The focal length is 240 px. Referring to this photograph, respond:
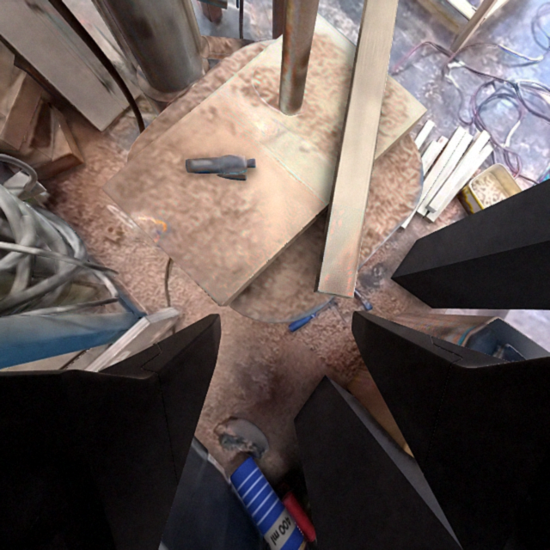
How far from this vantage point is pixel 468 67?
0.773m

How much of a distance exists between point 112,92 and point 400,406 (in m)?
0.966

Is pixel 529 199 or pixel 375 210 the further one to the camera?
pixel 529 199

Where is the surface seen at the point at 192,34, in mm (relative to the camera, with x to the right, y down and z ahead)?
(-94, -273, 270)

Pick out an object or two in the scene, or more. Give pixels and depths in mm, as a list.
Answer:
- light wooden strip (352,183): 190 mm
- grey cable coil (48,253): 350 mm

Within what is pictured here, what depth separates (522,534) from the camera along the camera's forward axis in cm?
4.7

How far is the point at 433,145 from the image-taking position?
68.7 centimetres

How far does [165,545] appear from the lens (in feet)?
1.123

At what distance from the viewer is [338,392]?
500mm

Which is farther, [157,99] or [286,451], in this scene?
[286,451]

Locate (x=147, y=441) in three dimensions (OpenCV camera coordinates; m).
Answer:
(-0.027, 0.036, 0.051)

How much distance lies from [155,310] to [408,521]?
0.624 meters

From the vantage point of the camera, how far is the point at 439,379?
6.1cm

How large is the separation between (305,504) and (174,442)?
27.19 inches

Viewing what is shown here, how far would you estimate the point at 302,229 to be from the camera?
201 millimetres

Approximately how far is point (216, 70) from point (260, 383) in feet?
2.050

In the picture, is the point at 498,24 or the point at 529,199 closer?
the point at 529,199

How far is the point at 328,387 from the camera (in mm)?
557
